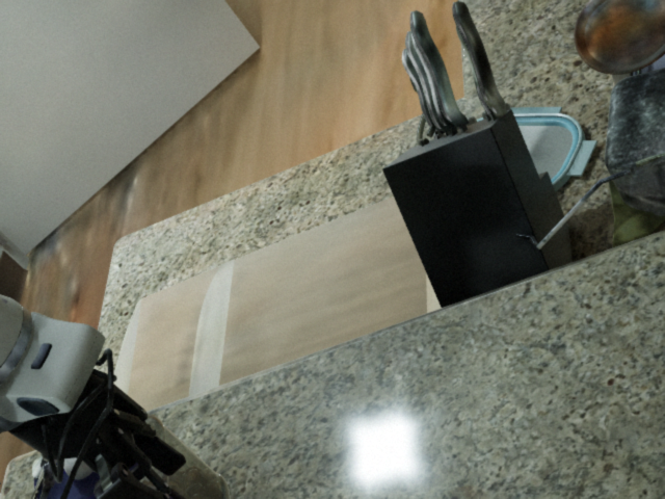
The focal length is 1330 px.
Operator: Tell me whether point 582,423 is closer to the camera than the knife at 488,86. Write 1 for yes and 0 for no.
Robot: 1
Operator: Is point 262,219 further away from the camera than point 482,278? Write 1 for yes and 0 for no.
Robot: 1
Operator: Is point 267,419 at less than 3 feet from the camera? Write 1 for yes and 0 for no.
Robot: 0
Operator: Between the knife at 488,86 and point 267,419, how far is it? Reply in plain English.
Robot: The distance is about 1.4 feet.
